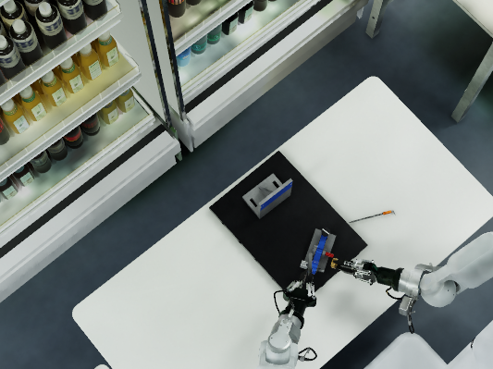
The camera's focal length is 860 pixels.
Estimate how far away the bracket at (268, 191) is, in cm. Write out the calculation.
Physical span ≈ 8.8 cm
Opposite edges: (261, 182), (278, 204)
Span in the image = √((278 - 261)² + (204 - 182)²) = 28 px
Distance = focal length × physical span / span in the image = 860 × 8.8 / 28 = 270.3 cm
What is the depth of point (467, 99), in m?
3.33
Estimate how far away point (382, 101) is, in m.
2.74
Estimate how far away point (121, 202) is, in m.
3.30
